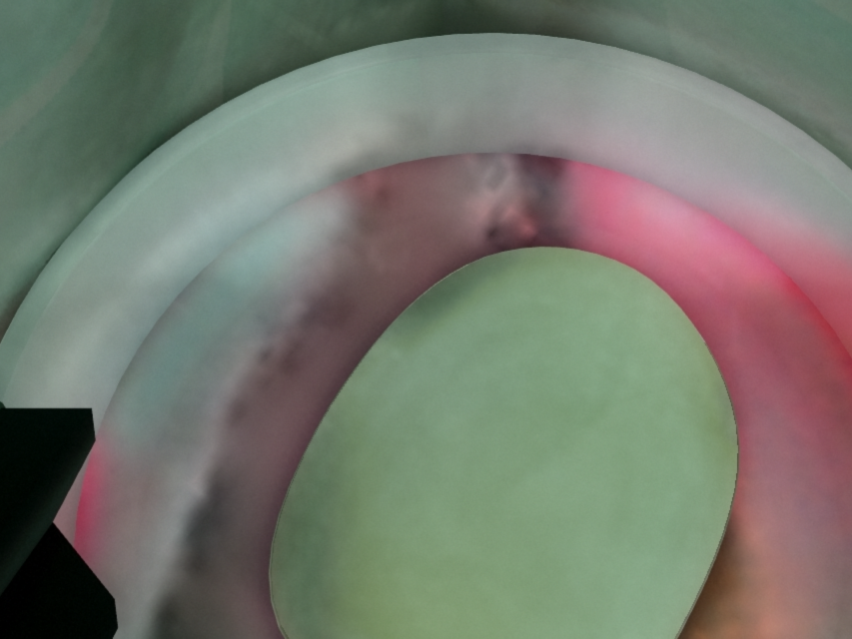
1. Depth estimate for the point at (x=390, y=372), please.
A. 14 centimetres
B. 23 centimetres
A
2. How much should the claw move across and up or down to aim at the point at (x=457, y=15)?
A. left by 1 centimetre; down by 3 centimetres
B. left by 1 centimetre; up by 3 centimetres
B
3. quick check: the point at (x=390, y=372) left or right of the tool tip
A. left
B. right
A
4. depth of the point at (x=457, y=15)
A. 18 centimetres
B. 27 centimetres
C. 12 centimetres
A
